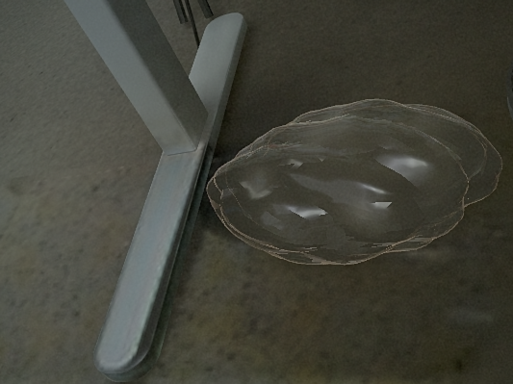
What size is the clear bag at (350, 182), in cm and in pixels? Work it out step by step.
Physical size ≈ 30.0 cm
Edges: (216, 214), (495, 149)
Size in the image = sqrt((495 - 216)^2 + (214 - 149)^2) = 286 px
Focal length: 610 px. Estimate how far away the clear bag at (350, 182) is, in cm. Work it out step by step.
Depth = focal length * physical size / size in the image = 610 * 30.0 / 286 = 64.0 cm
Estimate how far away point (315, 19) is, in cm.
101.7
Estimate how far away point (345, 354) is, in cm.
58.9
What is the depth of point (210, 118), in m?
0.873
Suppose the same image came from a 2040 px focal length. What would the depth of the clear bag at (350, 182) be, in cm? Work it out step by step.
Depth = focal length * physical size / size in the image = 2040 * 30.0 / 286 = 214.0 cm
